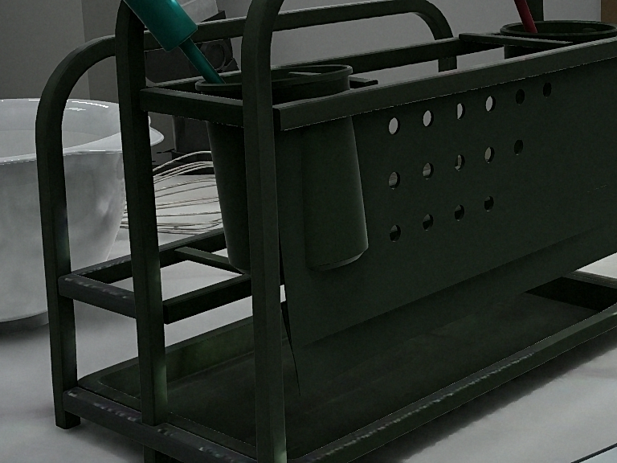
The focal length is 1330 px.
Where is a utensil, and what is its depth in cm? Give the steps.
Location: (154, 17)
Edges: (164, 49), (196, 24)
Apparent size = sqrt((196 - 164)^2 + (49 - 24)^2) = 41 px
Actual size ≈ 1.9 cm
Distance = focal length * actual size / apparent size = 1330 * 1.9 / 41 = 61.6 cm
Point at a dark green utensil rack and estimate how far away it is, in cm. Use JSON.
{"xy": [431, 271], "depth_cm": 68.7}
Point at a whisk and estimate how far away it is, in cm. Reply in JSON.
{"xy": [191, 230], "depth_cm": 108.4}
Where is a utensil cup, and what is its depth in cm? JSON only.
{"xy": [344, 228], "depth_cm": 61.8}
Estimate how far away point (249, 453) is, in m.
0.638
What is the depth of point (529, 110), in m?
0.737
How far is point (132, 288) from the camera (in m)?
0.961
